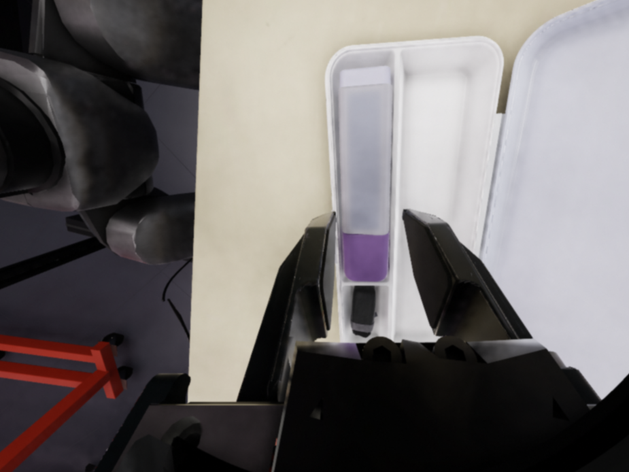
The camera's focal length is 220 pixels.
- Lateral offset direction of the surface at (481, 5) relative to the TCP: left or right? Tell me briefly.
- The surface at (481, 5)? right.
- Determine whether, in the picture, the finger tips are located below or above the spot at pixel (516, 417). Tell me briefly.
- The finger tips appear above the spot at pixel (516, 417) in the picture.
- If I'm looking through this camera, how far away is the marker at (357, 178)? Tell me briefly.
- Estimated at 119 millimetres.
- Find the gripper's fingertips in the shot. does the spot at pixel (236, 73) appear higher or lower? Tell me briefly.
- In the shot, the spot at pixel (236, 73) appears higher than the gripper's fingertips.
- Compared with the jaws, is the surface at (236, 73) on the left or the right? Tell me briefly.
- My answer: left.
